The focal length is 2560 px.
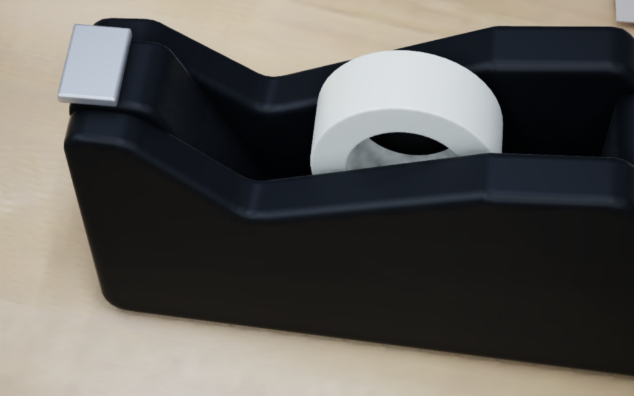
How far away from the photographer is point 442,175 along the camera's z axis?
565mm

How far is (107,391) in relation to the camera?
1.931 feet

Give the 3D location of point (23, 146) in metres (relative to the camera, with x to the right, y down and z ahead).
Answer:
(-0.074, -0.013, 0.641)

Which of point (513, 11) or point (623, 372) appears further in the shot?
point (513, 11)

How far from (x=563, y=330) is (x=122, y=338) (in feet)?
0.339

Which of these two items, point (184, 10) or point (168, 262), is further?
point (184, 10)

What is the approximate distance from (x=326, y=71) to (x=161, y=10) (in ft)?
0.300

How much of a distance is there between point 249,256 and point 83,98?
0.054 m

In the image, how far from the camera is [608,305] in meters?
0.579

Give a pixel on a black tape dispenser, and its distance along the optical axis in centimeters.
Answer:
(531, 177), 56.0 centimeters

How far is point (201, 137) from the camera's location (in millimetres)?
585

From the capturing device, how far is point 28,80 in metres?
0.658

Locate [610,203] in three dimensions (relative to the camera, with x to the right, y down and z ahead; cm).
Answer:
(6.4, 0.1, 55.5)

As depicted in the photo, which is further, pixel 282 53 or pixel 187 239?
pixel 282 53

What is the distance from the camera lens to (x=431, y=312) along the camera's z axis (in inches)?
23.20

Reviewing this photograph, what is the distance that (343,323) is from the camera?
23.48 inches

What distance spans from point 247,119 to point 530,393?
0.092 metres

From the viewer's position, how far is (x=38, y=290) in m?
0.609
